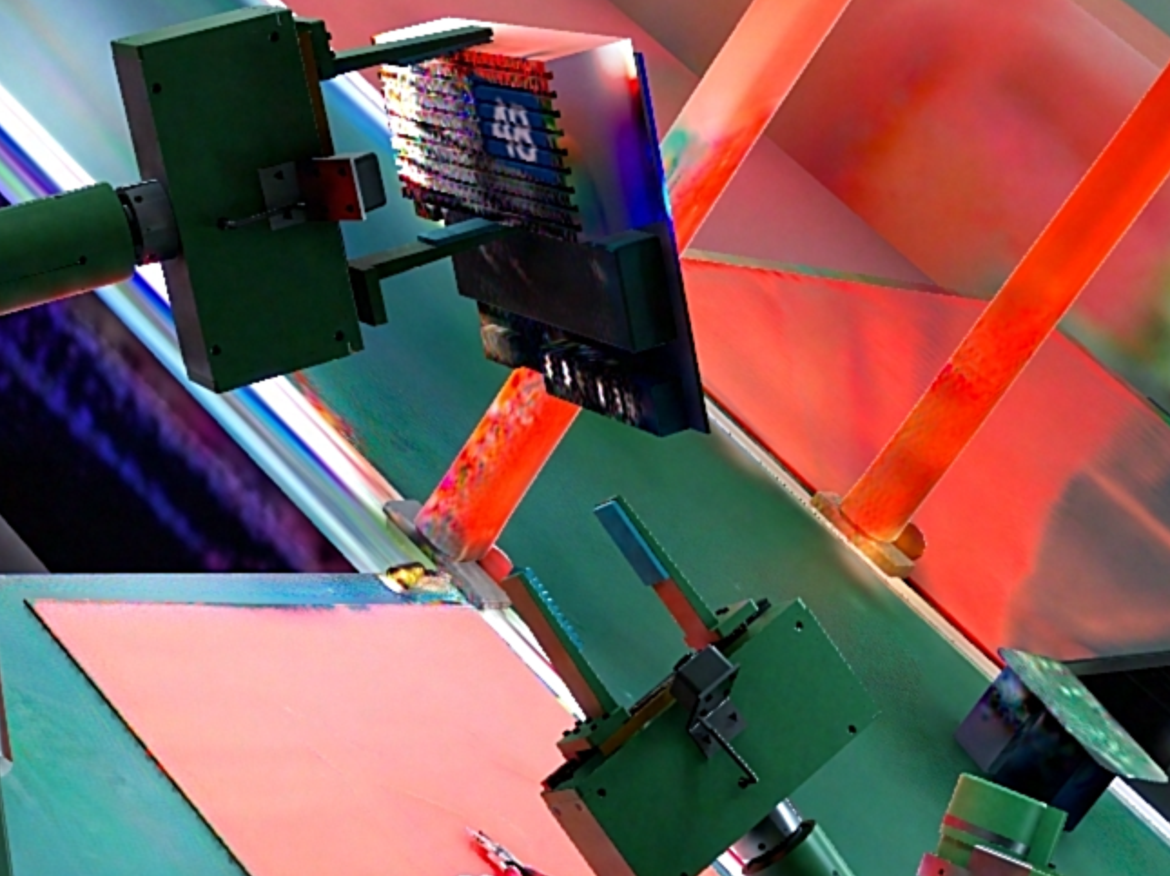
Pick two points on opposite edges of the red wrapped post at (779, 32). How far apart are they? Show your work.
Actual size ~ 5.3 cm
Opposite edges: (747, 11), (812, 54)
Apparent size = sqrt((812 - 747)**2 + (54 - 11)**2) = 78 px
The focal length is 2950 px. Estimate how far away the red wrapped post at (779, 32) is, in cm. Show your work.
Depth = focal length * actual size / apparent size = 2950 * 5.3 / 78 = 200.4 cm
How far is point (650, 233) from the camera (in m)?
1.279
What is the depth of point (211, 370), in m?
1.270
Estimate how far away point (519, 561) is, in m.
2.172
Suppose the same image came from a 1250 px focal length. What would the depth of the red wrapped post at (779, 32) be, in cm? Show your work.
Depth = focal length * actual size / apparent size = 1250 * 5.3 / 78 = 84.9 cm
